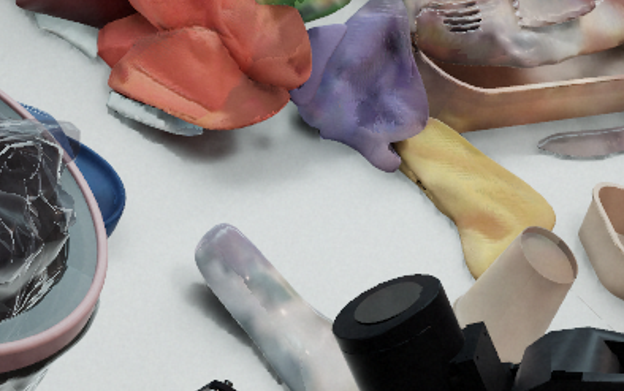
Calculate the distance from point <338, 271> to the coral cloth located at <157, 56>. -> Approximately 0.21 m.
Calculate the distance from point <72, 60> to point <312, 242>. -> Approximately 0.23 m.
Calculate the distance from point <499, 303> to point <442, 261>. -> Approximately 0.10 m.
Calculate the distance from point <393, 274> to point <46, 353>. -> Approximately 0.72 m.
